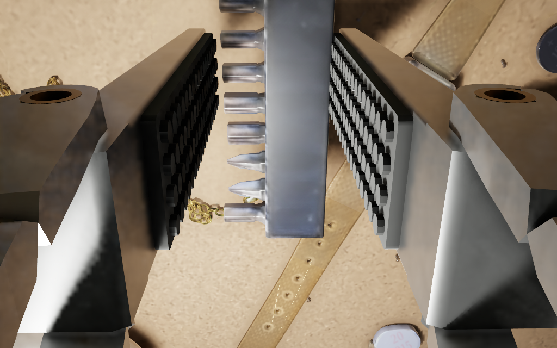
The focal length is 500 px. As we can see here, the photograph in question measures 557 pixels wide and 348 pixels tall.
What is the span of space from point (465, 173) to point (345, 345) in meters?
0.180

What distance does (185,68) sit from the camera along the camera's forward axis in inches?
3.53

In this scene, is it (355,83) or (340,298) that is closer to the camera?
(355,83)

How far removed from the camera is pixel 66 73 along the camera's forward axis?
16.6cm

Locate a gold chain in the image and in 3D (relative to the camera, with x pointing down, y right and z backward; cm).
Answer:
[189,205], at (1.2, -3.3, -18.4)

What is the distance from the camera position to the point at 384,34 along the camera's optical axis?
163 mm

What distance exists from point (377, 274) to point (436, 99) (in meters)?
0.143

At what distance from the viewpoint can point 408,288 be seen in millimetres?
204

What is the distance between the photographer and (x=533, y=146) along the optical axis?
39 millimetres

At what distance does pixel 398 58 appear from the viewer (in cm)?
9.4

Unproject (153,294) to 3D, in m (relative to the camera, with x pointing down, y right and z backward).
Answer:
(0.049, -0.050, -0.202)

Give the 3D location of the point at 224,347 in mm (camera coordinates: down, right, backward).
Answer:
(74, -23, -214)

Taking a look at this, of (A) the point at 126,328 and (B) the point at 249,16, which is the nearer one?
(A) the point at 126,328

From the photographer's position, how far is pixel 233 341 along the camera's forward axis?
0.698ft

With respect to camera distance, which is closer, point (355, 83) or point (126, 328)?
point (126, 328)

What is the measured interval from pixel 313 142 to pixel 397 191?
68 millimetres

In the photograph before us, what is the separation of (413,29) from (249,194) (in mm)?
77

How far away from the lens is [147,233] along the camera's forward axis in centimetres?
6.7
